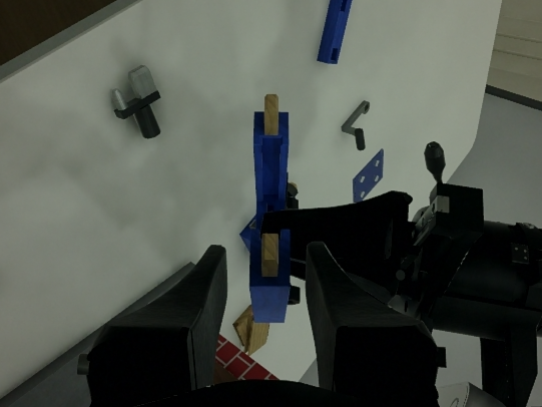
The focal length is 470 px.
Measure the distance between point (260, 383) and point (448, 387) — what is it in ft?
0.557

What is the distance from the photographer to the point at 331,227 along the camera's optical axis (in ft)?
0.814

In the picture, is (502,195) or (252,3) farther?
(502,195)

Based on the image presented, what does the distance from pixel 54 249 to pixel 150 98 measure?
0.347 ft

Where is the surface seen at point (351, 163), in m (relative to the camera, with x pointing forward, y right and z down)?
(0.543, 0.093, -0.046)

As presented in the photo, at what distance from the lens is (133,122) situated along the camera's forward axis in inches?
11.29

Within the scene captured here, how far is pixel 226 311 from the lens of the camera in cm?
45.7

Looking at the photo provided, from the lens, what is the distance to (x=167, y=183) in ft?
1.080

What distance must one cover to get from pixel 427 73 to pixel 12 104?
0.523m

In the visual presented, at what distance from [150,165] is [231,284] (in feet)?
0.569

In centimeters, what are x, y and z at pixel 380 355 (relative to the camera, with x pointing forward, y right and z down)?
(11.1, 2.6, 3.6)

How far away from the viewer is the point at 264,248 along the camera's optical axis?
6.66 inches

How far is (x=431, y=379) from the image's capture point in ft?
0.375

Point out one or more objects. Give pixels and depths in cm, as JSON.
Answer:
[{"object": "rail", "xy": [336, 18], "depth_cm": 38.9}, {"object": "dark grey crank handle", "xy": [346, 126], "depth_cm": 48.6}]

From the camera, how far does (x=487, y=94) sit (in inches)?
44.45

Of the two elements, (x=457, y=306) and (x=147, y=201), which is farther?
(x=147, y=201)

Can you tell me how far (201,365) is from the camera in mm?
126

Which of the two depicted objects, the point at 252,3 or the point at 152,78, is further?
the point at 252,3
